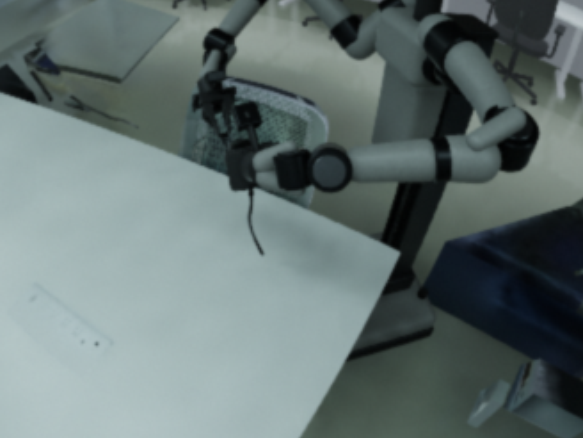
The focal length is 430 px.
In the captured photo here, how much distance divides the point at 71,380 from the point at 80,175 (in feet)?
2.220

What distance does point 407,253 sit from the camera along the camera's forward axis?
1.477 m

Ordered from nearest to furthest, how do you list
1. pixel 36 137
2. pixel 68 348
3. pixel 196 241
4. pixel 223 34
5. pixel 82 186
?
pixel 68 348 < pixel 223 34 < pixel 196 241 < pixel 82 186 < pixel 36 137

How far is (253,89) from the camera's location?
3.729 ft

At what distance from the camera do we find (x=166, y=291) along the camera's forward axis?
948mm

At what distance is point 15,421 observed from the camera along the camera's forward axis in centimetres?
69.2

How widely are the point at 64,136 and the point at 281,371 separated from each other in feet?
3.669

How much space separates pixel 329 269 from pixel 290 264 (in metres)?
0.095

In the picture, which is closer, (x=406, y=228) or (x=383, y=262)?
(x=383, y=262)

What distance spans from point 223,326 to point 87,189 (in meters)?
0.622

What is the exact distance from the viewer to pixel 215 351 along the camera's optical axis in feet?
2.805

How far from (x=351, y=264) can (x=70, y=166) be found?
92.0 cm

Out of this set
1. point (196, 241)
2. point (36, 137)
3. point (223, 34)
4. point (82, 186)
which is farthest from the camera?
point (36, 137)

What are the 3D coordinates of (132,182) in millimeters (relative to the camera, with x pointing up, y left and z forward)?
(113, 463, 1190)

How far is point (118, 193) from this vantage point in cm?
115.9

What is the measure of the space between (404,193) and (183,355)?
821 millimetres

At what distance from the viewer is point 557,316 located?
143.1 centimetres

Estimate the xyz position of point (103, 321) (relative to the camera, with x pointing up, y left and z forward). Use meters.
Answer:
(-0.229, 0.423, 0.880)

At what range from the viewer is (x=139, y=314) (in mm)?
901

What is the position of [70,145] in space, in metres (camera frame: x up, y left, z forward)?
(0.269, 0.748, 1.313)

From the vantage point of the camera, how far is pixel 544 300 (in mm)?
1427

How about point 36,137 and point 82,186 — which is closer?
point 82,186

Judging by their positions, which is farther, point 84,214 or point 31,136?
point 31,136
